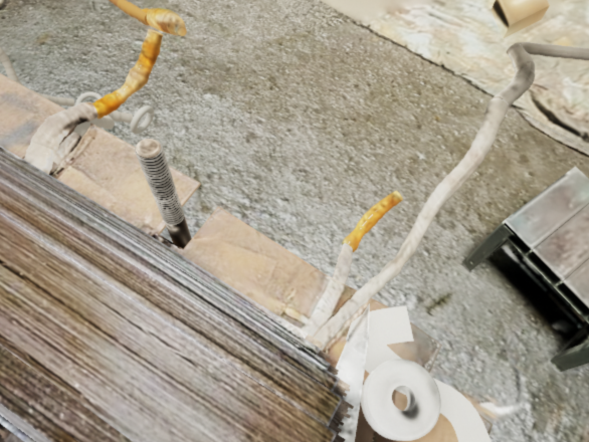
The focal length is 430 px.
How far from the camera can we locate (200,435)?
14.0cm

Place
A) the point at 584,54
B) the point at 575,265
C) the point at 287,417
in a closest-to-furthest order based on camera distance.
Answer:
1. the point at 287,417
2. the point at 584,54
3. the point at 575,265

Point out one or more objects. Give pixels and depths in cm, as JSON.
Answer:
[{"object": "threaded rod", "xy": [179, 228], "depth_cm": 25.2}, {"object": "white tape roll", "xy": [378, 406], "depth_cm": 20.6}]

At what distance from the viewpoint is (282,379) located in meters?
0.16

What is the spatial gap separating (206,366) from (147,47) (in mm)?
240

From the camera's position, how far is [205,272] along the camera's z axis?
0.21 meters

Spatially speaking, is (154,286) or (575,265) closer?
(154,286)

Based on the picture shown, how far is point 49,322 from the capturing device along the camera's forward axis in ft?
0.52

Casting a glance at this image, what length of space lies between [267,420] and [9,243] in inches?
4.69

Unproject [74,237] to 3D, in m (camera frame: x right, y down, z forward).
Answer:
(-0.090, 0.007, 0.183)

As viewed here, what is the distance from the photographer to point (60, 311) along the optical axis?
0.16 m

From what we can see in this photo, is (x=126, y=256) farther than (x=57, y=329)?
Yes

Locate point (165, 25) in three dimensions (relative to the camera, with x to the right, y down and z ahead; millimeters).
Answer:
(-85, -129, 294)

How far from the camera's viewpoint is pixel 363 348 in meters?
0.23

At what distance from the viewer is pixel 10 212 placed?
188mm

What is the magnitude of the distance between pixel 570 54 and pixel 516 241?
1.430ft

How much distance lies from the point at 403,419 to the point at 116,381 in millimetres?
132

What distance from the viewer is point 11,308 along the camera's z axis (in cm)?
16.0
